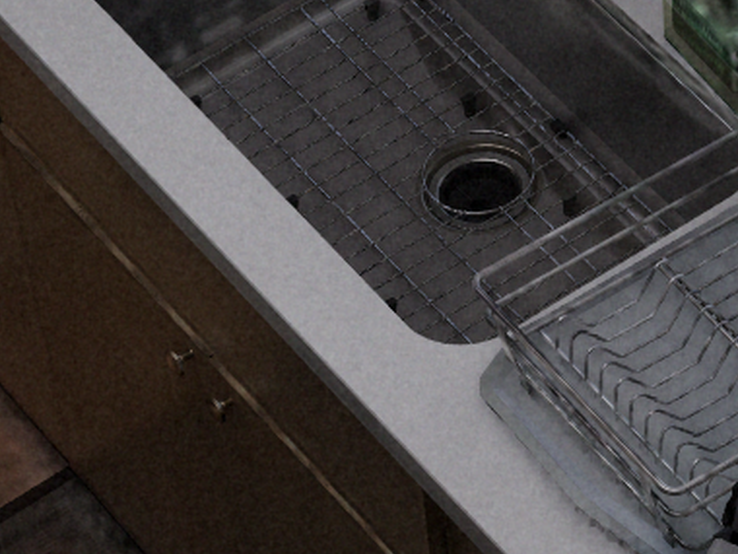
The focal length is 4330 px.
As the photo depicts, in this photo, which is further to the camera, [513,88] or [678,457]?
[513,88]

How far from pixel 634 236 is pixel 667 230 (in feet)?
0.143

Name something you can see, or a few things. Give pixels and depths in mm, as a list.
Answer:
- sink cabinet door (96, 350): 4838 mm
- sponge caddy (686, 35): 4304 mm
- dish drying rack (643, 481): 3860 mm

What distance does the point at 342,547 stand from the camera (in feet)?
14.503

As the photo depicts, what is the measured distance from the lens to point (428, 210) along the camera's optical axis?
452.6 centimetres

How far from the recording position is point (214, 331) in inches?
174.64

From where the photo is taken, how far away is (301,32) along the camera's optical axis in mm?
4732

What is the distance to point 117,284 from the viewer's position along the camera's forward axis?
4635mm

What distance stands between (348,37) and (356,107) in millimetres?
82

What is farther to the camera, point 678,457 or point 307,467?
point 307,467

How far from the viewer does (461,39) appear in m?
4.701

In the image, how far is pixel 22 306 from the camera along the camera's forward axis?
5.022 metres

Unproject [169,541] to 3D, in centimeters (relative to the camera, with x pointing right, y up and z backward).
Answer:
(-22.9, -30.4, -498.1)

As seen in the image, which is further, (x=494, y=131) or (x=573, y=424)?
(x=494, y=131)

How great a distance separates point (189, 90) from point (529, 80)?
0.370m

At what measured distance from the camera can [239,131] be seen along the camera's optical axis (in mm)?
4654

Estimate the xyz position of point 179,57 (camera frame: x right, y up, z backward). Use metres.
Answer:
(-0.204, 0.237, -4.672)

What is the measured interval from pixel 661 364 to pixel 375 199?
588mm
